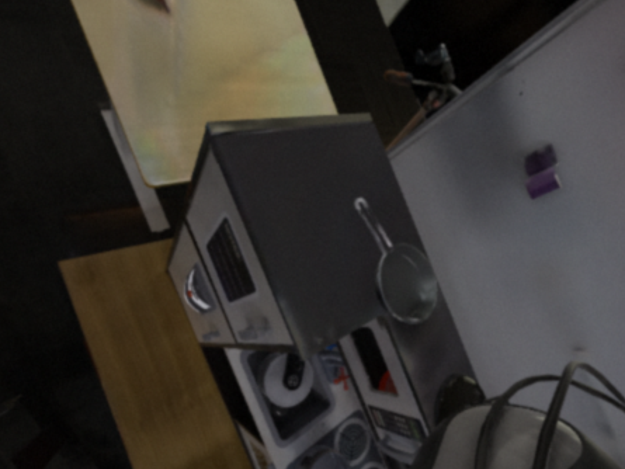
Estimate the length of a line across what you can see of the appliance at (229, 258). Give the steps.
Physical size: about 27.3 cm
Endpoints: (199, 184), (265, 343)
Apparent size = sqrt((265 - 199)^2 + (343 - 184)^2) = 172 px
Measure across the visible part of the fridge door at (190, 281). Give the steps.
Physical size: about 27.3 cm
Endpoints: (176, 248), (216, 342)
Apparent size = sqrt((216 - 176)^2 + (342 - 248)^2) = 102 px
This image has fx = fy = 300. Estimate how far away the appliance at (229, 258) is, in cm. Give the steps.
Depth = focal length * physical size / apparent size = 300 * 27.3 / 172 = 47.6 cm
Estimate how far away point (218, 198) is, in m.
0.426
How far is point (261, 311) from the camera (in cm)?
43.8
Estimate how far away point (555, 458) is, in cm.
13.8
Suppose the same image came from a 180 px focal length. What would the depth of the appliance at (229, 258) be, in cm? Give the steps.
Depth = focal length * physical size / apparent size = 180 * 27.3 / 172 = 28.6 cm
